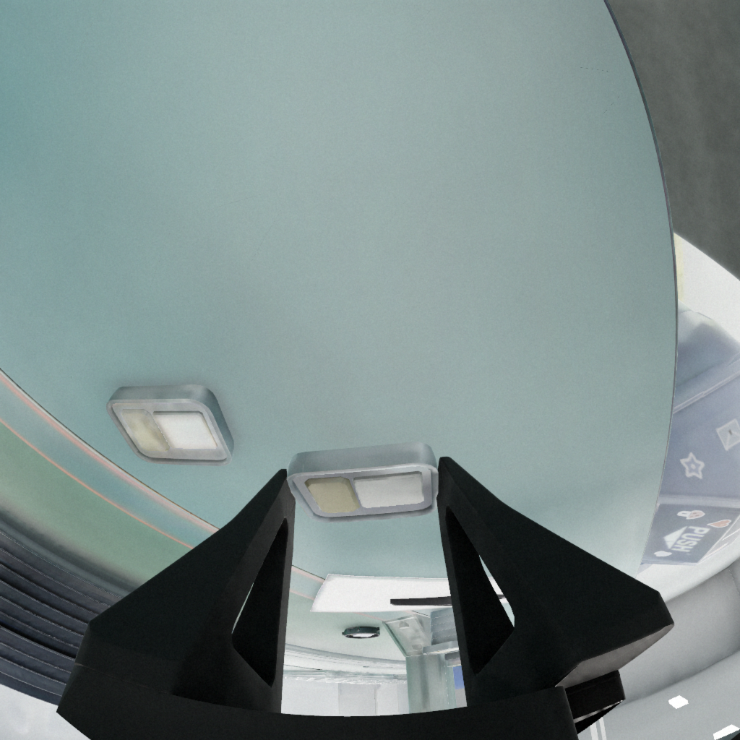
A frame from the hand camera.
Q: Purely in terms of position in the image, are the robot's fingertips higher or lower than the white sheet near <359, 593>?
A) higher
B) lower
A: A) higher
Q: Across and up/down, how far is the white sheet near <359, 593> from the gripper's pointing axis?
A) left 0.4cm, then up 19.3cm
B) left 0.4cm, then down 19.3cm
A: B) left 0.4cm, then down 19.3cm
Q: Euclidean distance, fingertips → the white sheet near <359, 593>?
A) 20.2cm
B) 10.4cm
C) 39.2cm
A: A) 20.2cm
